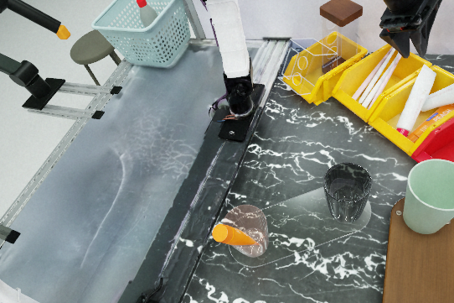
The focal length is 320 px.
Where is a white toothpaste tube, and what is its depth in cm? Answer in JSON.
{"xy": [425, 82], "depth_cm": 67.4}
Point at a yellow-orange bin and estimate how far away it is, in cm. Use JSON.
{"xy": [386, 114], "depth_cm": 71.0}
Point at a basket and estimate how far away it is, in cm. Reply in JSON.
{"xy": [103, 25], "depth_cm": 106.7}
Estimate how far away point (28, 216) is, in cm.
85.8
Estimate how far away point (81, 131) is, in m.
1.003
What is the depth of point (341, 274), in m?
0.581
